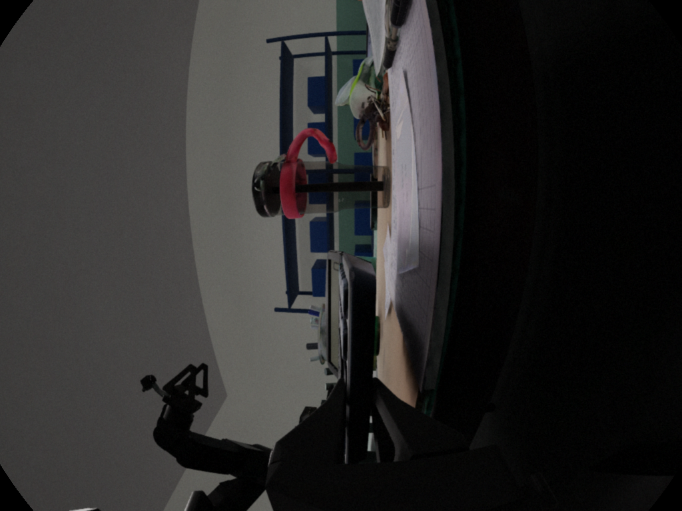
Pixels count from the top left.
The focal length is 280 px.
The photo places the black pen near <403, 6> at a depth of 11.9cm.
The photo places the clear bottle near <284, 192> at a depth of 37.6cm.
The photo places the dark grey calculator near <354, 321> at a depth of 11.6cm.
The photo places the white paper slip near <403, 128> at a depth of 19.3cm.
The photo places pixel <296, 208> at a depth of 39.1cm.
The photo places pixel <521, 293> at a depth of 13.0cm.
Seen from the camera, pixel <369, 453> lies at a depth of 46.2cm.
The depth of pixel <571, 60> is 58.0cm.
